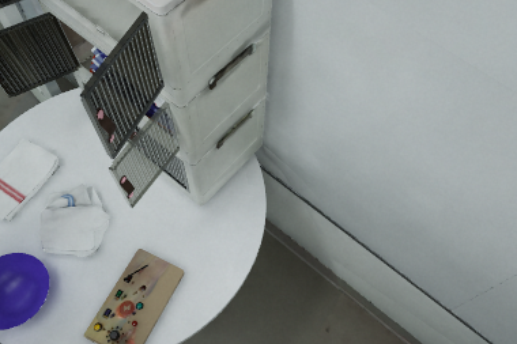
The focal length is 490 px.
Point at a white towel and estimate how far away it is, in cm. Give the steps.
Location: (67, 229)
Endpoints: (70, 254), (80, 185)
Size in the image = √((80 − 70)² + (254 − 185)²) = 70 px
Physical size ≈ 19.7 cm
Depth = focal length × physical size ÷ size in the image = 490 × 19.7 ÷ 70 = 137.9 cm
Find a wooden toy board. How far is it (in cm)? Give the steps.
Location: (161, 278)
Endpoints: (111, 291), (159, 318)
Size in the image = √((159 − 111)² + (318 − 291)²) = 55 px
Physical size ≈ 15.0 cm
Depth = focal length × physical size ÷ size in the image = 490 × 15.0 ÷ 55 = 133.6 cm
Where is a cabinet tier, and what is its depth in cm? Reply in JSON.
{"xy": [223, 10], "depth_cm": 91.6}
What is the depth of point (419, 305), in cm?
171.4
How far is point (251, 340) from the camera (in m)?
2.005
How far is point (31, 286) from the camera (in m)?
1.323
